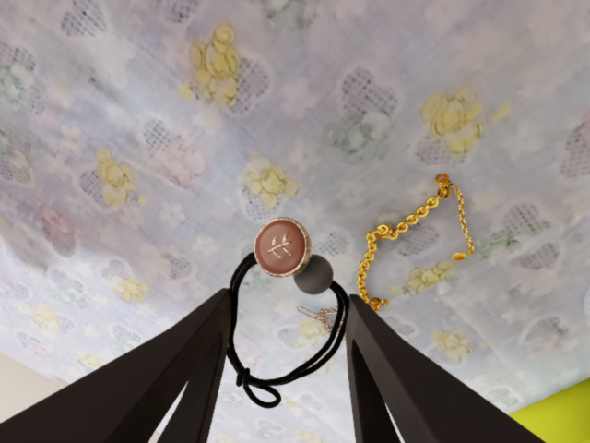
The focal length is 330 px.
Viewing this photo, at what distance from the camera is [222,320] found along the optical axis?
3.97 inches

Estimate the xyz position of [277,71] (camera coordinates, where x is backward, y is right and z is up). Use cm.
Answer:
(-14.3, -0.8, 6.5)

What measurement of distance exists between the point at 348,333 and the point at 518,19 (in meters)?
0.130

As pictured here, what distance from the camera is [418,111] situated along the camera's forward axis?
5.61 inches

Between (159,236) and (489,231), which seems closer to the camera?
(489,231)

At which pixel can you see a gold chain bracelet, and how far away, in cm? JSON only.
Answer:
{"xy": [423, 211], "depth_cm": 16.5}

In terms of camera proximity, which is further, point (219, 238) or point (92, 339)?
point (92, 339)

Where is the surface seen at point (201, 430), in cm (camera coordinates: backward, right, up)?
(-8.7, -2.5, -5.6)

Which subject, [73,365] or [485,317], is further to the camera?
[73,365]

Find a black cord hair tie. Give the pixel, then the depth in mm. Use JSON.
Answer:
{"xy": [293, 248], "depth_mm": 92}

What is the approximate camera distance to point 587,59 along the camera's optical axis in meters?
0.124

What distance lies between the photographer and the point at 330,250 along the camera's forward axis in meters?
0.190

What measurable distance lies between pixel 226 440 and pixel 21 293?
23.8 centimetres

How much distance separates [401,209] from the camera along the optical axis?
0.554 feet

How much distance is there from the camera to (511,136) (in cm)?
14.2

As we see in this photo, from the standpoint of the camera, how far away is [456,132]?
0.475ft

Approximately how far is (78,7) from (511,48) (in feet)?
0.587

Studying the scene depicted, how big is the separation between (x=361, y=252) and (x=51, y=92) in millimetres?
182

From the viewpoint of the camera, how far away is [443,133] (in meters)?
0.146
